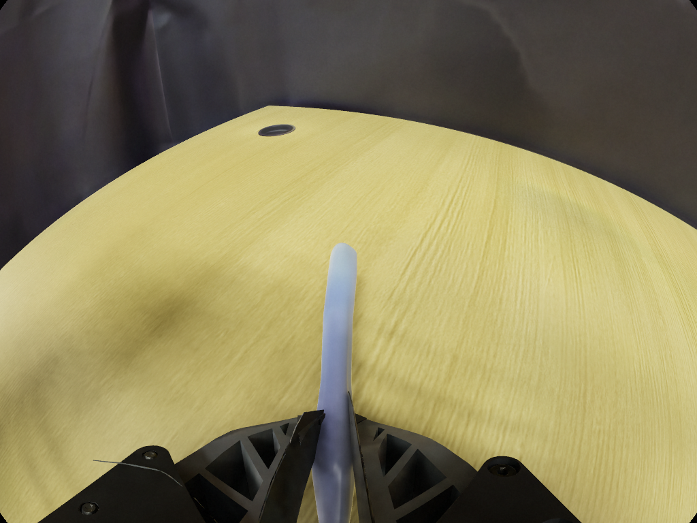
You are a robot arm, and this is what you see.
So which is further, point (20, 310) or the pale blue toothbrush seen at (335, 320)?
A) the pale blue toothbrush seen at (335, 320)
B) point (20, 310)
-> B
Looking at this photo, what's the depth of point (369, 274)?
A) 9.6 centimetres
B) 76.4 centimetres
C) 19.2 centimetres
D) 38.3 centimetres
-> C
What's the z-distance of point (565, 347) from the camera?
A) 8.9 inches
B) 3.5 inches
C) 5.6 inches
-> C
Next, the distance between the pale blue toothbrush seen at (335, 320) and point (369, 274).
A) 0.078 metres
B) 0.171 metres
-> A
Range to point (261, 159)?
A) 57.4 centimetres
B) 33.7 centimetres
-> B
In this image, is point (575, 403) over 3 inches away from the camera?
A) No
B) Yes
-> B
